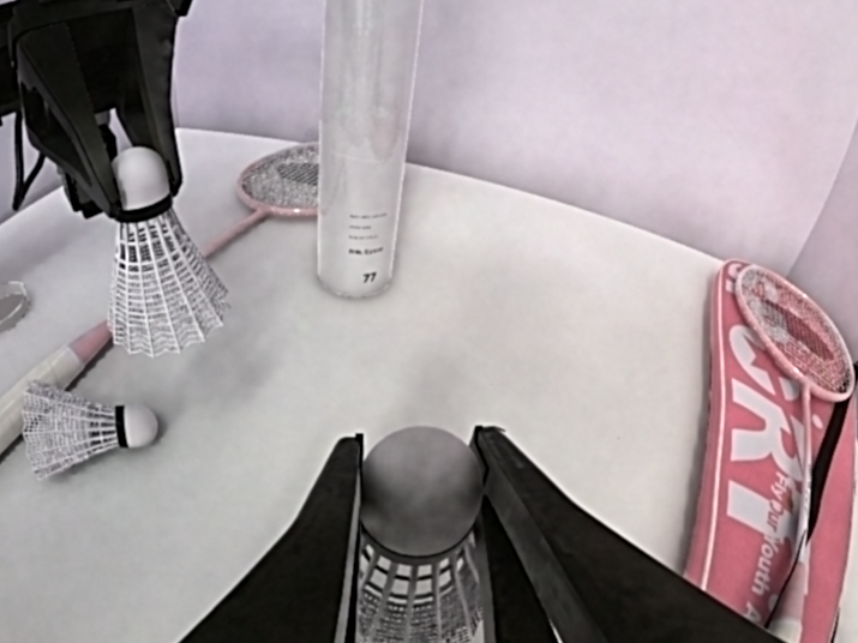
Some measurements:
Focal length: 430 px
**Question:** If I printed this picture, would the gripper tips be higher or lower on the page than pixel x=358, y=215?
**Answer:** In the picture, the gripper tips appear lower than pixel x=358, y=215.

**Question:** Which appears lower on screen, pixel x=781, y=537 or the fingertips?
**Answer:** In the image, pixel x=781, y=537 appears lower than the fingertips.

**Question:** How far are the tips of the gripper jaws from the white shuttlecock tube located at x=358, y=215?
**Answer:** The white shuttlecock tube located at x=358, y=215 is 9.3 inches away.

